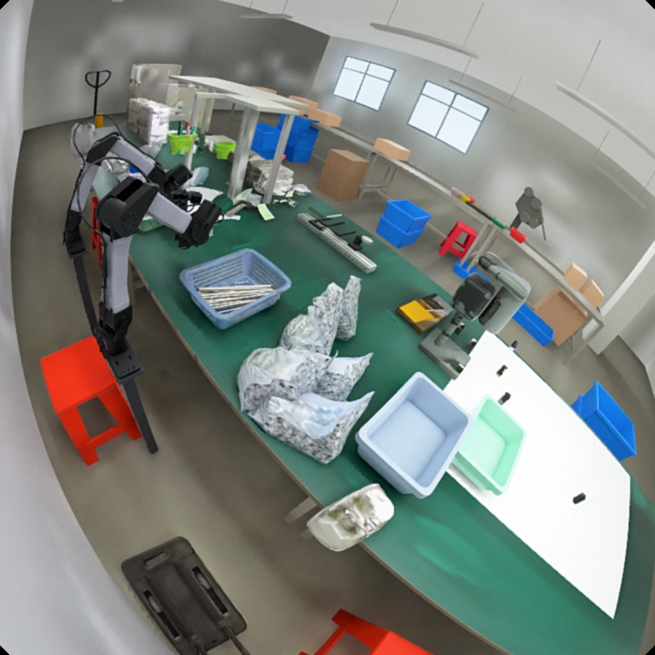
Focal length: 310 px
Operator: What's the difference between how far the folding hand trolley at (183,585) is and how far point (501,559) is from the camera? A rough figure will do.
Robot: Approx. 0.19 m.
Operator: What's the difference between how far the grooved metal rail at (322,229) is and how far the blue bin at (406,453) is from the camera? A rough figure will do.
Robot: Approx. 0.67 m.
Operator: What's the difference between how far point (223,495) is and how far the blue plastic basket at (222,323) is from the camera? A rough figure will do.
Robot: Approx. 0.34 m.
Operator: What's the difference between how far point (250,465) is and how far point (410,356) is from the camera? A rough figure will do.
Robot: Approx. 0.26 m.
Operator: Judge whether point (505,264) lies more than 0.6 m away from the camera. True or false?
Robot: True.
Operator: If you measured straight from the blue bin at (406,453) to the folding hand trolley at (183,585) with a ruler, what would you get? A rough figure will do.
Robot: Approx. 0.98 m.
